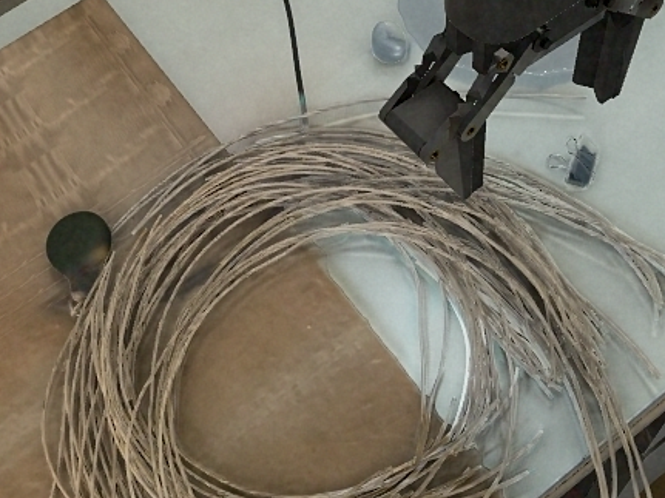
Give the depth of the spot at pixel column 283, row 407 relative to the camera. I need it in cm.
55 cm
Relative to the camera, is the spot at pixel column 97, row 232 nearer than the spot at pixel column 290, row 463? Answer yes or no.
no
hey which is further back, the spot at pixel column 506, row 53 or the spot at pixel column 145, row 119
the spot at pixel column 145, row 119
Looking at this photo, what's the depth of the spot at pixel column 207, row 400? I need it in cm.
56 cm
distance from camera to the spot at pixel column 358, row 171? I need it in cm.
60 cm
